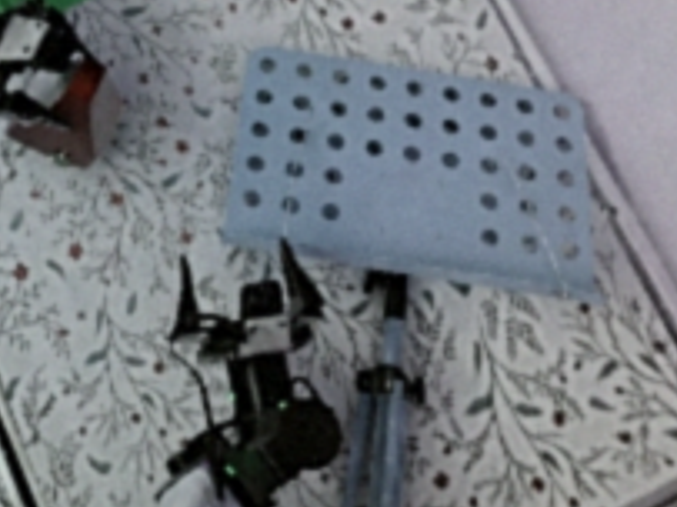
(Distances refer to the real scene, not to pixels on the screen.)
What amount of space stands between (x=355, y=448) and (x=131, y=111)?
1.435 ft

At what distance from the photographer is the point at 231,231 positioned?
3.267ft

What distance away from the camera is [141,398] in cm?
99.7

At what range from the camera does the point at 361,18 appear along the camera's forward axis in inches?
44.44

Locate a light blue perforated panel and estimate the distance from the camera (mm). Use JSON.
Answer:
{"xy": [445, 231], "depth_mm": 1050}

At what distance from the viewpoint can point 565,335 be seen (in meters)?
1.13

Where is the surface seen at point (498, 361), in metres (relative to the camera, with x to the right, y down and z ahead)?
(0.166, 0.113, 1.102)

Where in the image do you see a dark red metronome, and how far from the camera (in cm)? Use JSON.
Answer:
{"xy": [78, 145], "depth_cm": 93.5}

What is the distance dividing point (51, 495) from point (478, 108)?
63.5cm

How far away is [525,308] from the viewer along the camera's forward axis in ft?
3.67

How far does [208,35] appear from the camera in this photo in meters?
1.08

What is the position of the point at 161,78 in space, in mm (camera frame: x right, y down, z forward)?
(-207, -203, 1055)

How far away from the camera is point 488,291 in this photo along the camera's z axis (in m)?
1.11

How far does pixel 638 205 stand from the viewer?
3.888 ft
